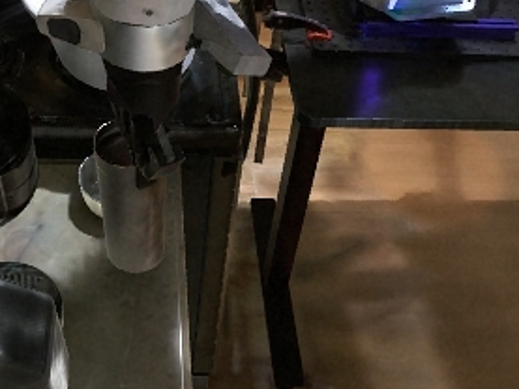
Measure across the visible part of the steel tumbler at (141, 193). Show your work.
Actual size ≈ 7.0 cm
Edges: (101, 199), (164, 191)
Size in pixels = sqrt((164 - 101)^2 + (199 - 191)^2) = 64 px
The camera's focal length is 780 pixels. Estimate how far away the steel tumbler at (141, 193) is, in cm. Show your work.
Depth = focal length * actual size / size in pixels = 780 * 7.0 / 64 = 85.3 cm
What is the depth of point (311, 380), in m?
1.921
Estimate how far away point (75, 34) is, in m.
0.656
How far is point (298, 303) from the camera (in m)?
2.064
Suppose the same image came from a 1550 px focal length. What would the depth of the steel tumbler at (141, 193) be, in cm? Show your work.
Depth = focal length * actual size / size in pixels = 1550 * 7.0 / 64 = 169.5 cm
